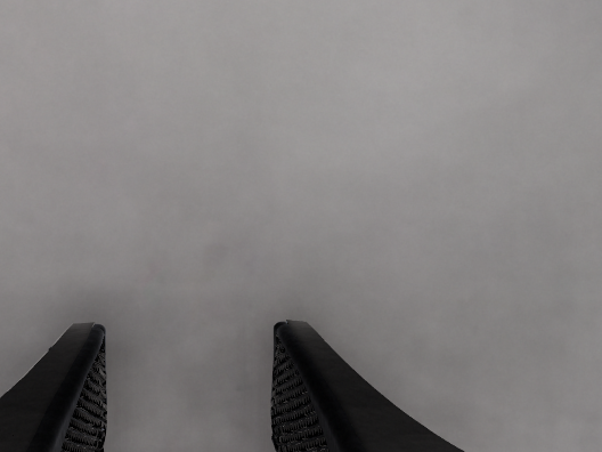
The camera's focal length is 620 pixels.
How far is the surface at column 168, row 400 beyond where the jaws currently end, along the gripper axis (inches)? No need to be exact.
About 1 in
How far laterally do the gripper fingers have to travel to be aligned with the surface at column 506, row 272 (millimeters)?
Right 80 mm
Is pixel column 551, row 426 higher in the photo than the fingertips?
No
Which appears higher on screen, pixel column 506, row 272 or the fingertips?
Pixel column 506, row 272
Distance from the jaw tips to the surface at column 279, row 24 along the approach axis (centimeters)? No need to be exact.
About 6 cm
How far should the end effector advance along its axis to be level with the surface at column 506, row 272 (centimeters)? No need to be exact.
About 3 cm
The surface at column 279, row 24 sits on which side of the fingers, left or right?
Right
